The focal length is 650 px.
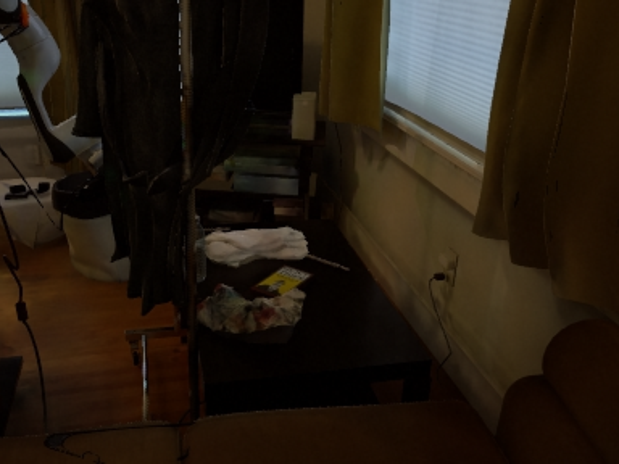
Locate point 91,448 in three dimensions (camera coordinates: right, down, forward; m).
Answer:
(-0.428, 0.424, 1.267)

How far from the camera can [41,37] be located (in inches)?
66.50

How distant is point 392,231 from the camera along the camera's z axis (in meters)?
2.813

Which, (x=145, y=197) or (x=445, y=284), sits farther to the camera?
(x=445, y=284)

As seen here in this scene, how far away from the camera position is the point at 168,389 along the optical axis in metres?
2.161

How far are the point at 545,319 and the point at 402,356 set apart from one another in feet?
1.504

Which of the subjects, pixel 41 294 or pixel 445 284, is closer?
pixel 445 284

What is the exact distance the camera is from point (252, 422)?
4.394 ft

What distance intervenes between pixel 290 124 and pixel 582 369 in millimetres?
2021

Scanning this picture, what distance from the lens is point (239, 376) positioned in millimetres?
1504

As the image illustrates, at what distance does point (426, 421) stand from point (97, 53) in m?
1.071

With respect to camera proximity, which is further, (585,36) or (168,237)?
(168,237)

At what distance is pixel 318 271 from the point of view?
200.8 cm

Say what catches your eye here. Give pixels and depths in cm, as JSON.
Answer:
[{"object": "mustard-brown curtain", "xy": [595, 215], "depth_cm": 125.2}, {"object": "yellow book", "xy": [268, 287], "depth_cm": 185.6}, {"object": "mustard-yellow window curtain", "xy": [348, 82], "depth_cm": 260.3}, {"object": "clothes hanging rack", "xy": [189, 276], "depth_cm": 142.7}, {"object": "white cloth", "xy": [220, 248], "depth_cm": 200.4}]

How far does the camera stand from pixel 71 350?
2.331m

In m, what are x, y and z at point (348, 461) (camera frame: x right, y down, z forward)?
(0.076, 0.445, 1.270)

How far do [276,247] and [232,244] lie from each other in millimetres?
143

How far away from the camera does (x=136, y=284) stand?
1.557 metres
